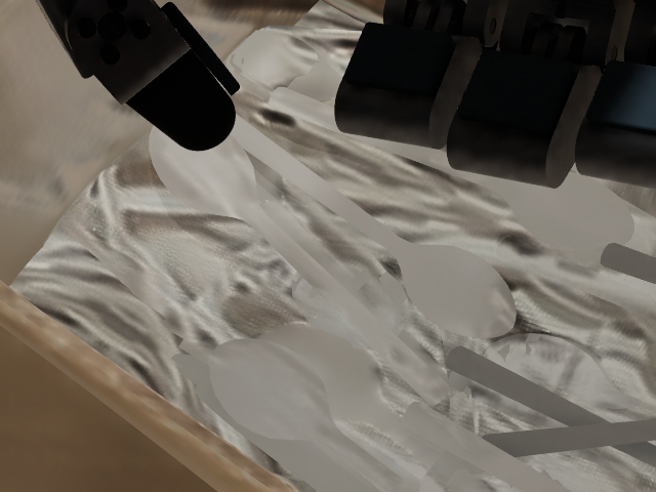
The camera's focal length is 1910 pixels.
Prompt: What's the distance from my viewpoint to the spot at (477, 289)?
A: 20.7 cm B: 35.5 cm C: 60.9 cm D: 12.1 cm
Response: C

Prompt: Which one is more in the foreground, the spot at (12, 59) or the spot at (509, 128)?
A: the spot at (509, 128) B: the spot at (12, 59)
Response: A

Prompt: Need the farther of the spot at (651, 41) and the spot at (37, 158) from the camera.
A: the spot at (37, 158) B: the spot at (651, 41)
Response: A

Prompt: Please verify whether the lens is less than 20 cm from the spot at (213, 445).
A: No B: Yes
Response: A

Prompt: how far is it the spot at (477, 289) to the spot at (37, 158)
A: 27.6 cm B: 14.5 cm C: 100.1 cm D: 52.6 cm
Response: B

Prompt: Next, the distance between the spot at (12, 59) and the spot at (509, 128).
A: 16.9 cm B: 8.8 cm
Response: A

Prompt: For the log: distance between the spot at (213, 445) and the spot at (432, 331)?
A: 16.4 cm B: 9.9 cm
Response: A

